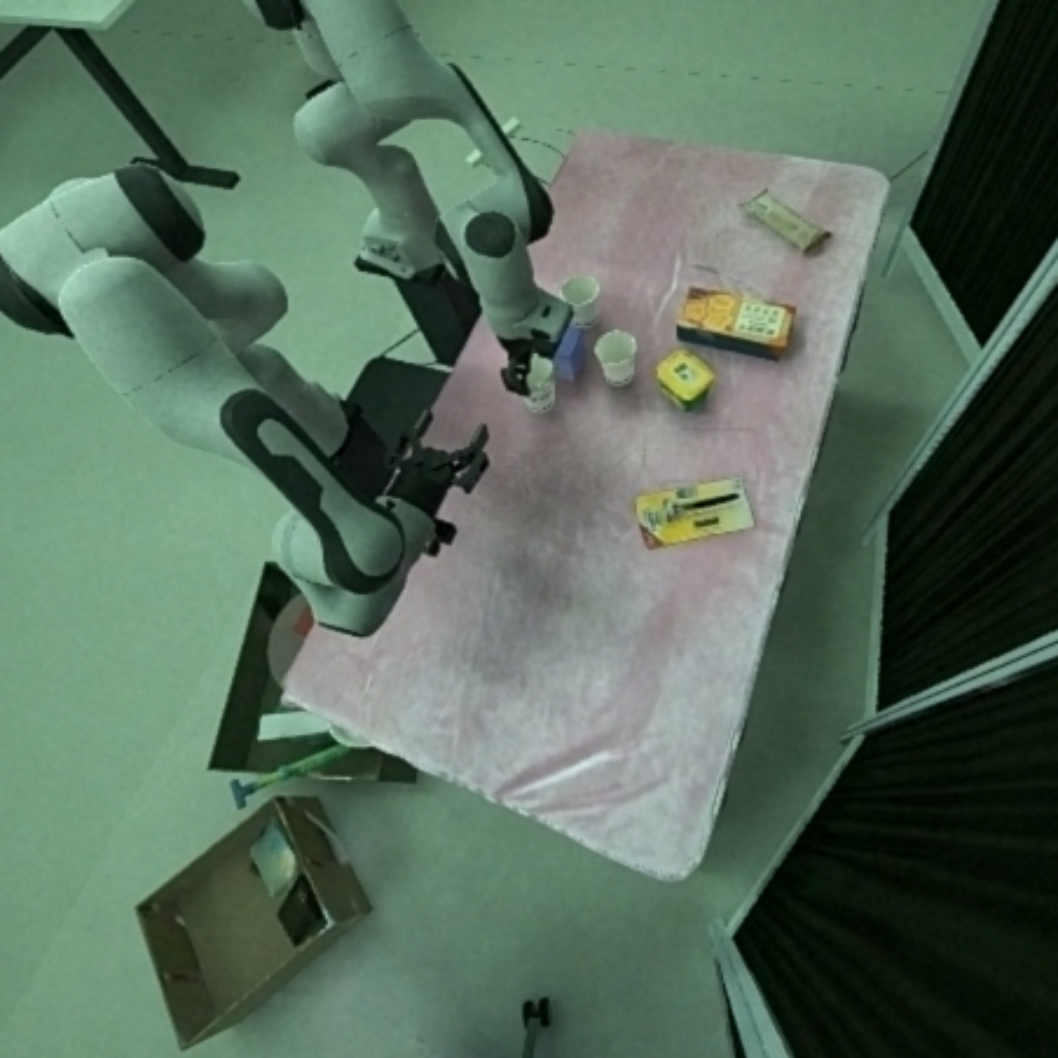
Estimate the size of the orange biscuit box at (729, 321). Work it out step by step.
Real size ≈ 19.9 cm
Opposite edges: (681, 311), (788, 334)
Size in the image = √((788 − 681)² + (334 − 311)²) = 109 px
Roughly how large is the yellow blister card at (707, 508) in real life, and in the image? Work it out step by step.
Real size ≈ 18.7 cm
Opposite edges: (639, 524), (748, 500)
Size in the image = √((748 − 639)² + (524 − 500)²) = 112 px
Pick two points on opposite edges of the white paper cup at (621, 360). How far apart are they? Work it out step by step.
Real size ≈ 9.6 cm
Opposite edges: (609, 332), (629, 380)
Size in the image = √((629 − 609)² + (380 − 332)²) = 52 px
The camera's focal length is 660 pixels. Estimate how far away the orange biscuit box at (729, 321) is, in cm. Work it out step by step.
Distance from the camera = focal length × real size / size in the image = 660 × 19.9 / 109 = 120.5 cm
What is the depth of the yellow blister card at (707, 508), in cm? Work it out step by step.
Distance from the camera = focal length × real size / size in the image = 660 × 18.7 / 112 = 110.2 cm
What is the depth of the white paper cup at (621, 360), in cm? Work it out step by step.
Distance from the camera = focal length × real size / size in the image = 660 × 9.6 / 52 = 121.8 cm
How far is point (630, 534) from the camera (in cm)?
112.6
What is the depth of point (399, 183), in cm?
127.9
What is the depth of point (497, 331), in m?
1.003
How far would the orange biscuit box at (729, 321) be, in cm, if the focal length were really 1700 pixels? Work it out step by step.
Distance from the camera = focal length × real size / size in the image = 1700 × 19.9 / 109 = 310.4 cm
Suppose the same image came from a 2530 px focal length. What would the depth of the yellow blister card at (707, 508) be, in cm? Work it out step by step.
Distance from the camera = focal length × real size / size in the image = 2530 × 18.7 / 112 = 422.4 cm
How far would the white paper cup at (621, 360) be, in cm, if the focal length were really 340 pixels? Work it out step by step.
Distance from the camera = focal length × real size / size in the image = 340 × 9.6 / 52 = 62.8 cm
